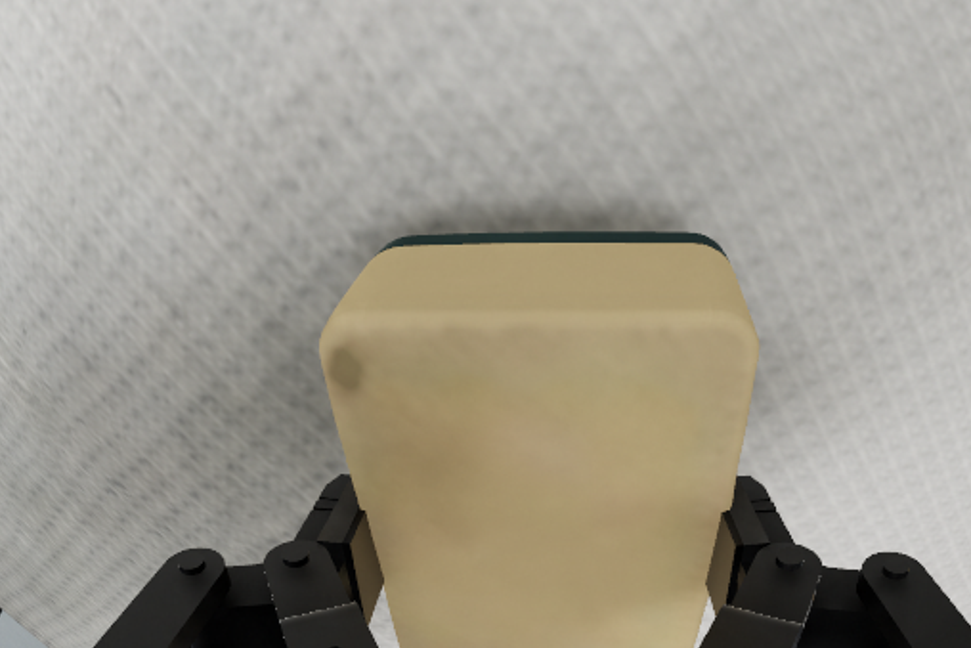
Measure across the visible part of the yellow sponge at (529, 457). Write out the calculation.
Physical span ≈ 7.2 cm
Edge pixels: (345, 457), (739, 457)
Span in pixels = 739 - 345 = 394 px
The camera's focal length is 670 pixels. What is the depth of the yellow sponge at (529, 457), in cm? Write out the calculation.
Distance from the camera = focal length * physical span / span in pixels = 670 * 7.2 / 394 = 12.2 cm
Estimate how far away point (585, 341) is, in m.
0.104
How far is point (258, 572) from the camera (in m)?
0.104
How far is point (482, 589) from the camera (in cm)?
13.0
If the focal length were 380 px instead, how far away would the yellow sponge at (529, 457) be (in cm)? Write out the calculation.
Distance from the camera = focal length * physical span / span in pixels = 380 * 7.2 / 394 = 6.9 cm
